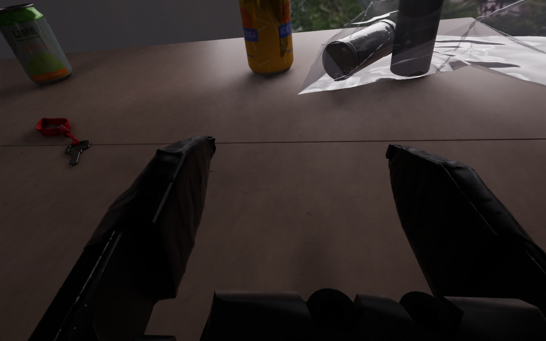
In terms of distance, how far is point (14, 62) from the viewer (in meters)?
0.677

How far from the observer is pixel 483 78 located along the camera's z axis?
33.5cm

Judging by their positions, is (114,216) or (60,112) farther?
(60,112)

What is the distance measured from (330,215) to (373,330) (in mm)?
172

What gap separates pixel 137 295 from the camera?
6.4cm

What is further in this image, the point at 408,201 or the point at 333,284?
the point at 333,284

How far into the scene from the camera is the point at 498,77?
33.3 cm

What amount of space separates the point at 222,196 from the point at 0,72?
2.268ft

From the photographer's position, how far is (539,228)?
17.1 cm

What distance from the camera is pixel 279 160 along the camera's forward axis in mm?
253

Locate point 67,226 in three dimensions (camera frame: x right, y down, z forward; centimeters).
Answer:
(-15.1, 4.1, 21.7)

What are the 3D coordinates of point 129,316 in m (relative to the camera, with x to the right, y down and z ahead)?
(-0.030, 0.030, 0.061)

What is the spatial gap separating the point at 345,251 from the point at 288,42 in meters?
0.313

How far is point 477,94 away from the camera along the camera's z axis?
30.6cm

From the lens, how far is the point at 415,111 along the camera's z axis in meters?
0.293

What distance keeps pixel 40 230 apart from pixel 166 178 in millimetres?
212

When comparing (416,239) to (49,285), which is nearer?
(416,239)
